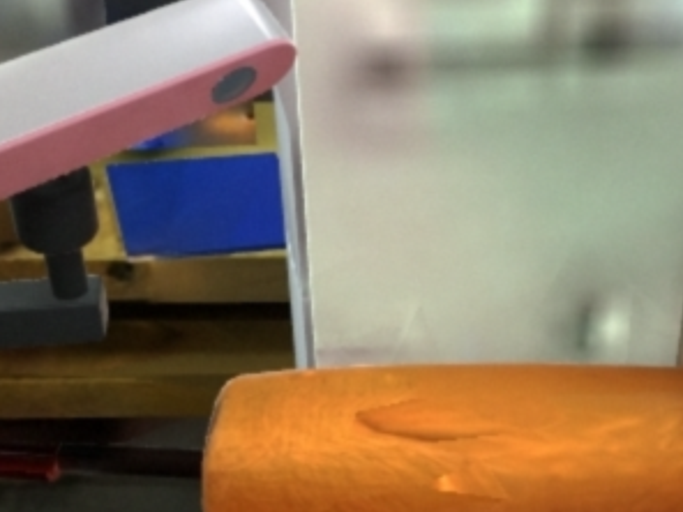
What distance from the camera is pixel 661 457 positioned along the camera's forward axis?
54.14 inches

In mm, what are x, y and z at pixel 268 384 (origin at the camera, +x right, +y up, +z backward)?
(-77, -137, -1429)

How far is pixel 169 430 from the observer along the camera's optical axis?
2.257m

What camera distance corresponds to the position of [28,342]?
0.513m

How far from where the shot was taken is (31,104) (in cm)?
43.7

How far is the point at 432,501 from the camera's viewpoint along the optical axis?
1.387m

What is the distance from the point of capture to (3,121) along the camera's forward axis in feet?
1.415

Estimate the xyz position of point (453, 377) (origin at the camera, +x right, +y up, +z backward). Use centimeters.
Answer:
(11.9, -12.9, -141.7)

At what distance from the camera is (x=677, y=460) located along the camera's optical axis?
54.13 inches

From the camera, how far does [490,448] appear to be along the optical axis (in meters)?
1.379

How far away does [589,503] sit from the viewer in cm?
137.9

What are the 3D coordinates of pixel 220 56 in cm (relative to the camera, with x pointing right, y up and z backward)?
(-4.1, 6.8, -46.5)
